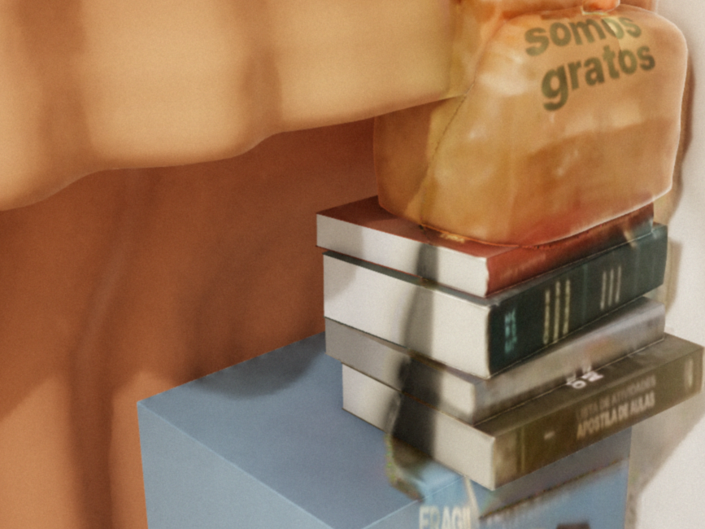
Seen from the camera, the grey book at 367,355 lies at a depth of 0.909 m.
The distance from the camera to the olive book at 621,384 comes out to 0.890 m.
From where the picture was taken, the orange plastic bag at 557,120 is about 0.814 m away.
The spot at pixel 415,234 sits 0.870 m from the camera.
The green book at 556,299 sits 0.869 m from the camera.
